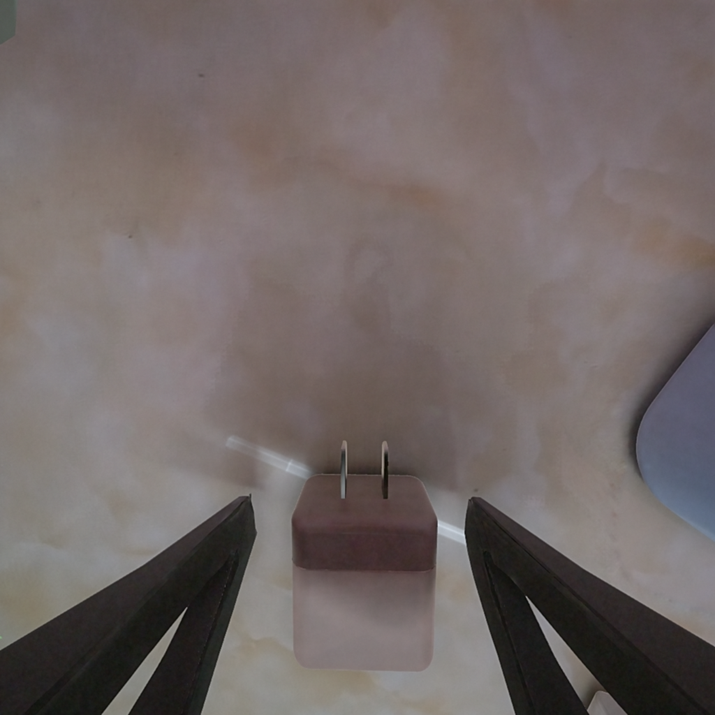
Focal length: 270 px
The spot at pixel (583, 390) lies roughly 3in from the fingertips.
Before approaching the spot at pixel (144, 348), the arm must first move 3in left and 2in up.
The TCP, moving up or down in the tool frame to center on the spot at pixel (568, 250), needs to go 3in up.
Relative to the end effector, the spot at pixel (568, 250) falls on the right.
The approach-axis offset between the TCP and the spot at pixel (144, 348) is 1in.
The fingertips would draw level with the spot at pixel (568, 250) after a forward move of 1in.
